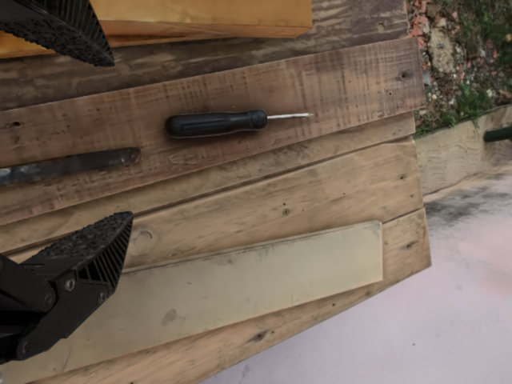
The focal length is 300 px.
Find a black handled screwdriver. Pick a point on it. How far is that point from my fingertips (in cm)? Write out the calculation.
Where the fingertips would meet: pixel (129, 141), depth ~ 19.6 cm
Black handled screwdriver: pixel (188, 127), depth ~ 24.6 cm
Forward = object depth - fingertip depth = 24.6 - 19.6 = 5.0 cm
Right of the fingertips ~ 2.7 cm
Down from the fingertips ~ -2.0 cm
Straight-line distance = sqrt(forward**2 + right**2 + down**2) = sqrt(5.0**2 + 2.7**2 + (-2.0)**2) = 6.0 cm
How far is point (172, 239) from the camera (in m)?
0.290
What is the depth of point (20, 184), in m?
0.226
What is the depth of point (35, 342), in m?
0.100
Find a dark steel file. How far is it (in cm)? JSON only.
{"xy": [58, 170], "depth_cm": 23.1}
